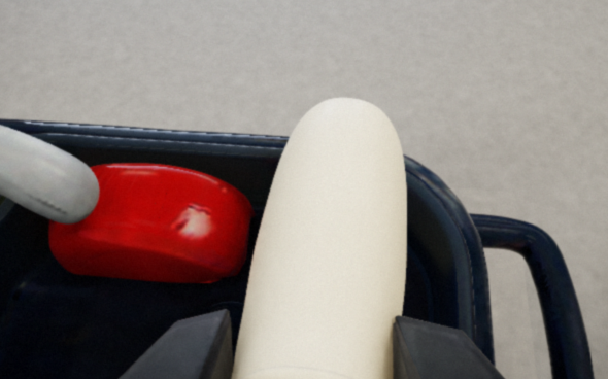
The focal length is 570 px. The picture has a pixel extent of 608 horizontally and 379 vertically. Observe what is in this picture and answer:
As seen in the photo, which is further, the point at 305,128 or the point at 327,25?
the point at 327,25

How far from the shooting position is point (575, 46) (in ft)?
3.072

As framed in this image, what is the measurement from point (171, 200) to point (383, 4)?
3.026ft

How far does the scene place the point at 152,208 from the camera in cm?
16.2

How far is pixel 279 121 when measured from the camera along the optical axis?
86.8cm

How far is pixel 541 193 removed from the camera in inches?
30.92

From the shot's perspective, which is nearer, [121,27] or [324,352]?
[324,352]

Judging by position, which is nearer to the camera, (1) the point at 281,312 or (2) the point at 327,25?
(1) the point at 281,312

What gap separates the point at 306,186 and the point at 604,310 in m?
0.710

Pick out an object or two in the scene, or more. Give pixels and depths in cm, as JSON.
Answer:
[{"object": "white bottle", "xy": [334, 200], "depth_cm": 10.2}]

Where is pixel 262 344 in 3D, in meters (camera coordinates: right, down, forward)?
(-0.006, 0.024, 0.088)

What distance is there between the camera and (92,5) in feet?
3.360

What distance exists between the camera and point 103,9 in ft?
3.338

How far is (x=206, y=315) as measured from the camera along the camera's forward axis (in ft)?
0.315

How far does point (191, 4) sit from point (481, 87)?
52.9cm

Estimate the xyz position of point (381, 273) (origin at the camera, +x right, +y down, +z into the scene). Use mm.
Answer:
(13, 14, 98)

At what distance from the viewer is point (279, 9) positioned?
39.57 inches
